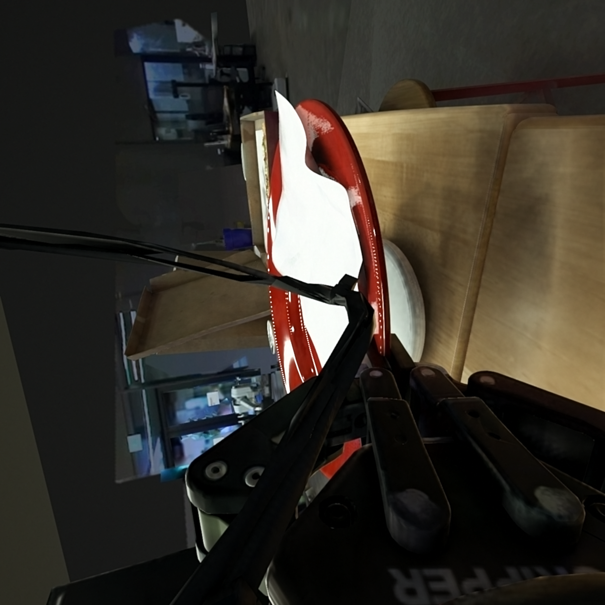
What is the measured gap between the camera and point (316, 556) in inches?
2.53

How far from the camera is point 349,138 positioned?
0.515 feet

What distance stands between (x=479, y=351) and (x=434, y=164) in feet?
0.517

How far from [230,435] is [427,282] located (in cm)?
27.3

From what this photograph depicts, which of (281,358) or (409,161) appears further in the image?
(281,358)

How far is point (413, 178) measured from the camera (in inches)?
12.70

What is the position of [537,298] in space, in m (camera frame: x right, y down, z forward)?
(0.145, -0.003, 0.213)

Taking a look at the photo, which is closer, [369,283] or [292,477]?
[292,477]

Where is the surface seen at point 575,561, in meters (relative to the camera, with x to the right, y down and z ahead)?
(0.049, 0.047, 0.062)

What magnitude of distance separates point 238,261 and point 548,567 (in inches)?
51.88

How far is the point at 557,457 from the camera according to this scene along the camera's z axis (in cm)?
11.0

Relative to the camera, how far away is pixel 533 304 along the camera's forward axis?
0.709ft

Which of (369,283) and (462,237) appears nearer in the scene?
(369,283)

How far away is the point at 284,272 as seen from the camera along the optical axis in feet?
1.151

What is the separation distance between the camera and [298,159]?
254mm

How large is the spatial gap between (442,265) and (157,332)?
2.953 feet

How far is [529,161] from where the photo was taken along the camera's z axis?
0.205 meters
